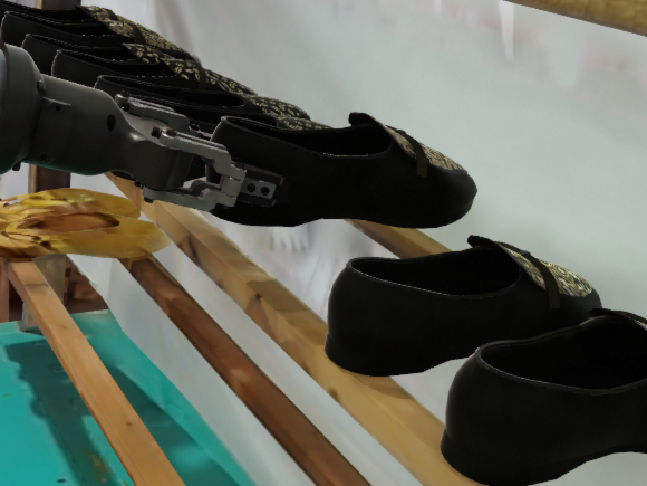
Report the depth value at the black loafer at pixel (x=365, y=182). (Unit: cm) ~53.7 cm
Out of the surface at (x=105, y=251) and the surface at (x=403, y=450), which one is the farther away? the surface at (x=105, y=251)
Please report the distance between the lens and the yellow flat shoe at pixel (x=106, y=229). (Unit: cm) ~106.6 cm
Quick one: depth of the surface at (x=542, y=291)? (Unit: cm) ~51.1 cm
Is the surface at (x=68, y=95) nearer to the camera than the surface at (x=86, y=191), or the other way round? the surface at (x=68, y=95)
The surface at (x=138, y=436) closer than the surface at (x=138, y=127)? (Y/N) N
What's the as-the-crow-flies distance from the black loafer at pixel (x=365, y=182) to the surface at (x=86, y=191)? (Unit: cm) ~75.6 cm
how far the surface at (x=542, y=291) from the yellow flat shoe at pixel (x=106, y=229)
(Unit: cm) ~70.4 cm
